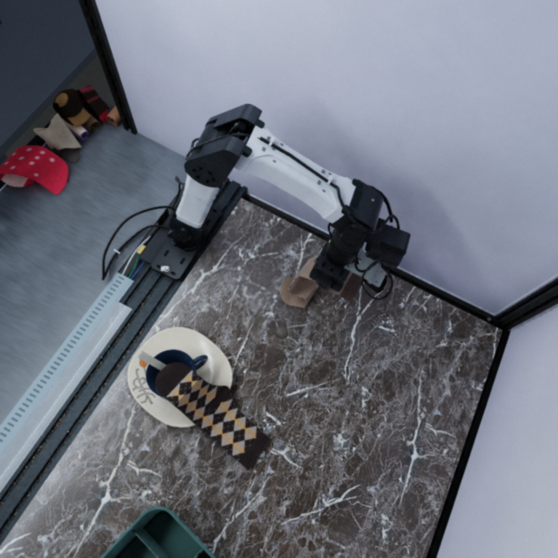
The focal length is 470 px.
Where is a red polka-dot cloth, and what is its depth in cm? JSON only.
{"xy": [50, 174], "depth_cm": 106.1}
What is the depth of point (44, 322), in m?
0.965
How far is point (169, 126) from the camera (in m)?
1.079
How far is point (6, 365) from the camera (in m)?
0.924
